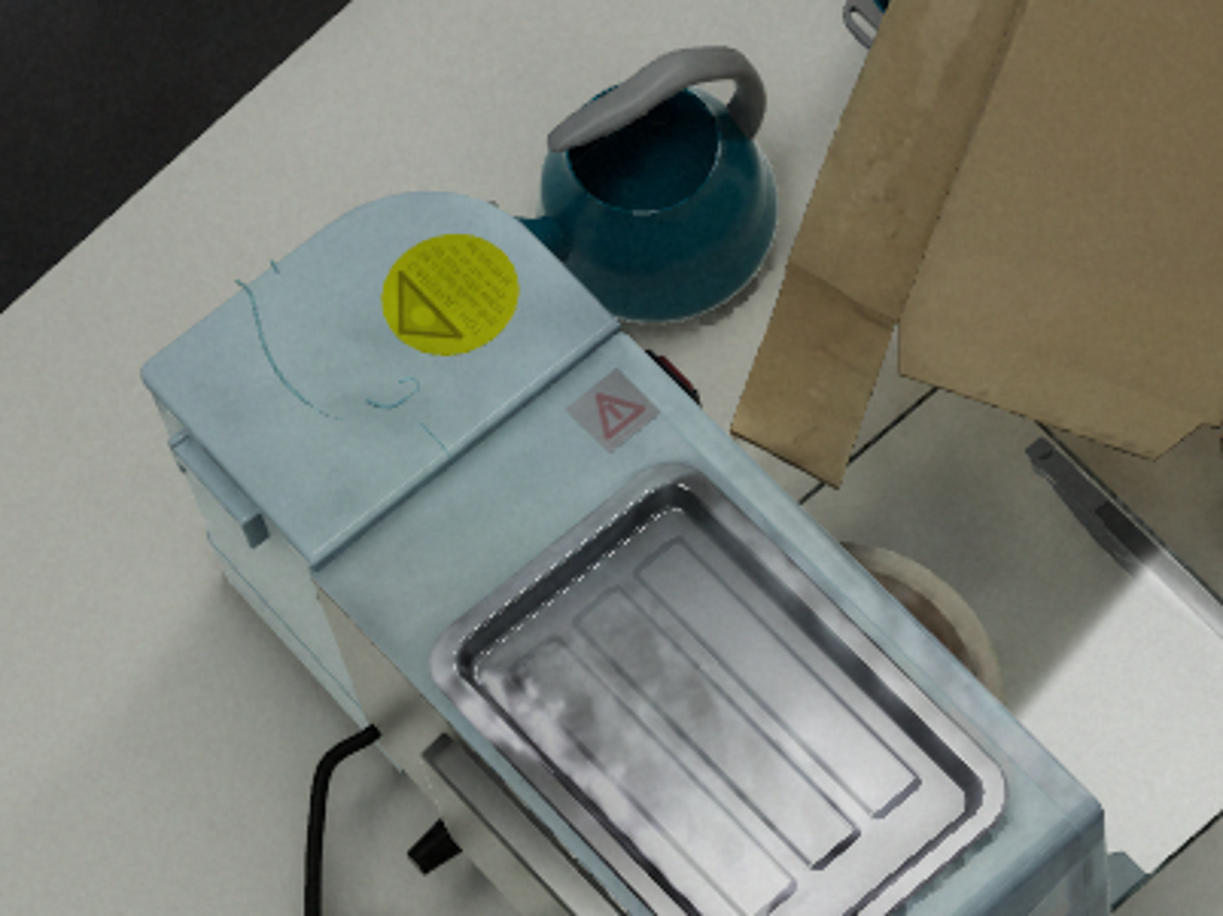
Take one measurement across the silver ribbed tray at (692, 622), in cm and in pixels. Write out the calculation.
True size ≈ 14.9 cm
Opposite edges: (592, 848), (842, 610)
Apparent size = √((842 − 592)² + (848 − 610)²) = 345 px
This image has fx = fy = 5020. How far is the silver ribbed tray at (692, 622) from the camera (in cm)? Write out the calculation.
Depth = focal length × true size / apparent size = 5020 × 14.9 / 345 = 216.8 cm
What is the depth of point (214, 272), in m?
2.495
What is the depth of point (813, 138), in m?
2.510
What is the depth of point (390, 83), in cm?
254.2
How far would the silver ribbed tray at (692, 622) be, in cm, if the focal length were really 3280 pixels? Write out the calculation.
Depth = focal length × true size / apparent size = 3280 × 14.9 / 345 = 141.7 cm
